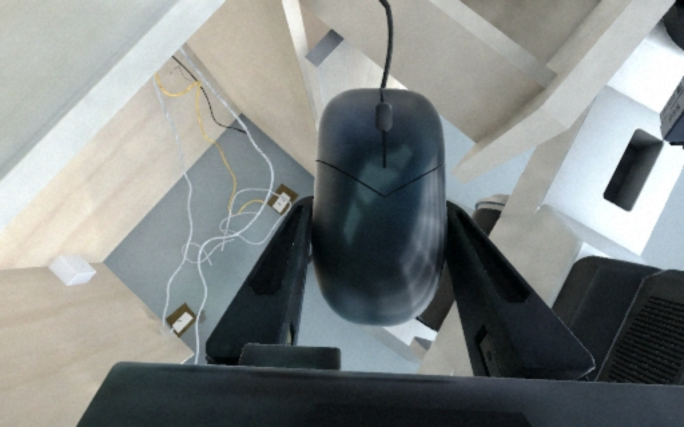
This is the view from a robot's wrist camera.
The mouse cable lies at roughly 12.6 cm from the camera.
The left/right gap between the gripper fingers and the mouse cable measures 0.4 cm right.
